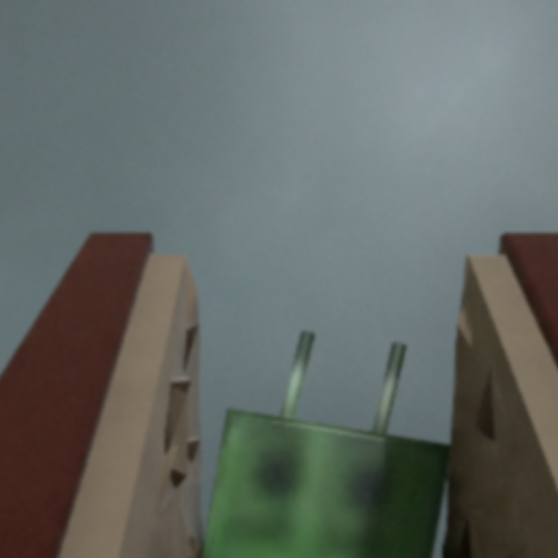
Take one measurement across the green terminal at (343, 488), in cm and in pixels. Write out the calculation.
Physical size ≈ 1.3 cm
Edges: (216, 466), (440, 506)
Size in pixels = √((440 - 216)² + (506 - 466)²) = 228 px
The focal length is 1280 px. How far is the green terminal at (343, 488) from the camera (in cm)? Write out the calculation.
Distance from the camera = focal length · physical size / size in pixels = 1280 · 1.3 / 228 = 7.3 cm
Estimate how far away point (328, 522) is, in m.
0.070
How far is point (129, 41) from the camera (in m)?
0.132
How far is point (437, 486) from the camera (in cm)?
7.1
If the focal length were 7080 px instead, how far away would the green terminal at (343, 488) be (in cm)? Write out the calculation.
Distance from the camera = focal length · physical size / size in pixels = 7080 · 1.3 / 228 = 40.4 cm
